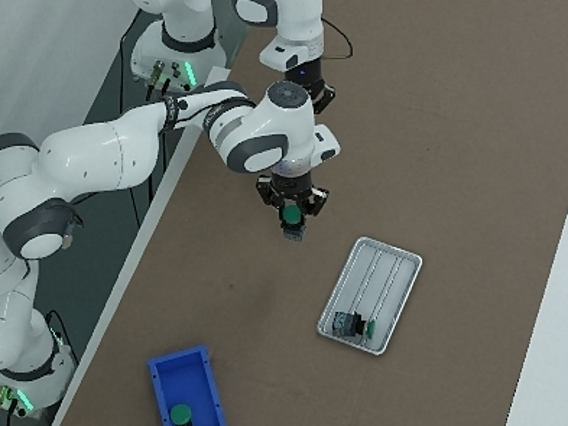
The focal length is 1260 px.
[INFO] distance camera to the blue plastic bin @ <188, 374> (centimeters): 244
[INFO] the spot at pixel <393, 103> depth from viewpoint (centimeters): 275
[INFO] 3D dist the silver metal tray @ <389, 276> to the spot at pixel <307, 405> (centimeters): 32
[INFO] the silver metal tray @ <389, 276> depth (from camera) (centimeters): 253
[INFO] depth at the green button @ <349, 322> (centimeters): 245
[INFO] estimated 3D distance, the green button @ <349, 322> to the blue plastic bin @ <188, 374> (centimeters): 33
